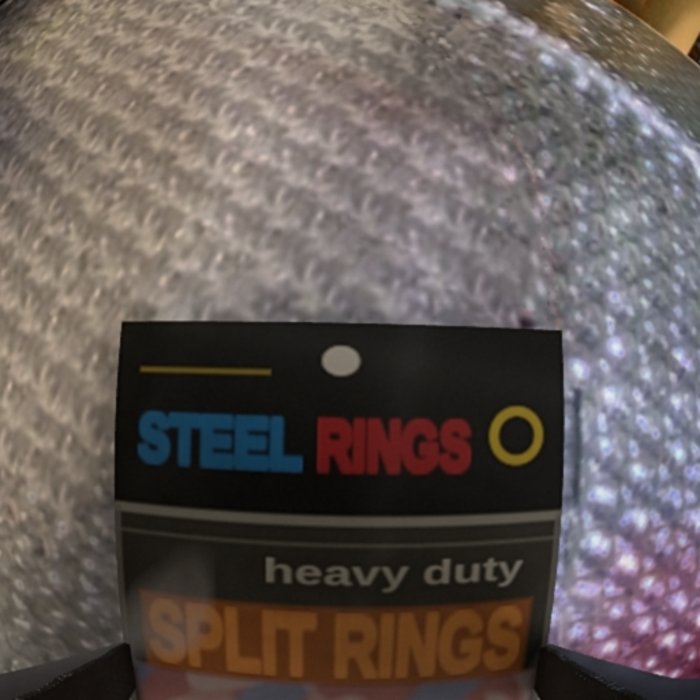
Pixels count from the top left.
Give the depth of the empty packet near <400, 502> relative to the camera. Answer in cm.

6.4 cm

Give me the depth of the spot at <234, 352>. Answer in cm.

6.7 cm

What's the depth of the spot at <202, 655> in this frame? Answer in cm.

6.0 cm

What is the distance between the camera and the spot at <251, 459>? Answer in cm.

6.5 cm

How far back from the lens is the spot at <508, 339>? Answer in cm.

6.8 cm

